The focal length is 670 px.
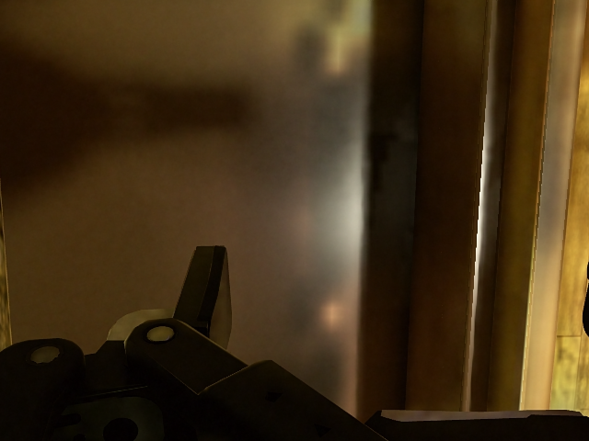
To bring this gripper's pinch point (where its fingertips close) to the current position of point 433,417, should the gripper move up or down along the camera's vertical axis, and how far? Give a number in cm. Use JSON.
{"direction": "down", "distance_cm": 1.9}

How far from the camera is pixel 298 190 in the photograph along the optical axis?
1.237 ft

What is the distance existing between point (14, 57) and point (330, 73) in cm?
16.8

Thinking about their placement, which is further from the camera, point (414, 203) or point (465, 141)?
point (414, 203)

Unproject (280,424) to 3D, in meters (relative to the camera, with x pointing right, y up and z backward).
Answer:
(-0.002, -0.026, -0.085)

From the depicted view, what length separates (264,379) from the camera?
9.4 cm

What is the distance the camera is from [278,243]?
38.2 cm

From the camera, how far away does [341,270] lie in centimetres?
38.9

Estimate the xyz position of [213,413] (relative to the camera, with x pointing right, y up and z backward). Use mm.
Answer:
(-11, -27, -92)

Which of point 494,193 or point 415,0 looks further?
point 415,0

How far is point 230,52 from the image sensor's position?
1.178 feet

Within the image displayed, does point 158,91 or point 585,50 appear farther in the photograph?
point 585,50

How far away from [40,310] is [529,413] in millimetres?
329

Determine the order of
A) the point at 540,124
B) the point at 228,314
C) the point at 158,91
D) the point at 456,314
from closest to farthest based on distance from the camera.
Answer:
the point at 228,314
the point at 540,124
the point at 456,314
the point at 158,91

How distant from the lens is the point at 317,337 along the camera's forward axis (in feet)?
1.296

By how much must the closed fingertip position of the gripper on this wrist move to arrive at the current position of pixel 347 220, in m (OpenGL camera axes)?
(0.003, 0.010, -0.212)

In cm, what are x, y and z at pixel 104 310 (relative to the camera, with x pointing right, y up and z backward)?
(-10.8, -5.1, -37.9)

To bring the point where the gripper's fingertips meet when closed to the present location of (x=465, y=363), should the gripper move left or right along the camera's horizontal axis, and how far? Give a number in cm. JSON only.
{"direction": "right", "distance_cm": 5.1}

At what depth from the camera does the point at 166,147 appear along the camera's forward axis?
0.365 metres

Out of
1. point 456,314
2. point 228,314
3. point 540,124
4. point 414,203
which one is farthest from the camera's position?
point 414,203

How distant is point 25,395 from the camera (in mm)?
97

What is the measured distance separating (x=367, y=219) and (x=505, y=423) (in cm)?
28.8

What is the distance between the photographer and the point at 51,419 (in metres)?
0.096

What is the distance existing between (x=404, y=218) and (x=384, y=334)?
0.071m

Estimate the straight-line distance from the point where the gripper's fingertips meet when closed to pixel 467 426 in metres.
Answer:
0.077

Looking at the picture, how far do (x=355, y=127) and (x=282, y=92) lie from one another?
0.149 feet

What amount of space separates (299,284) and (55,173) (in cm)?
14.9
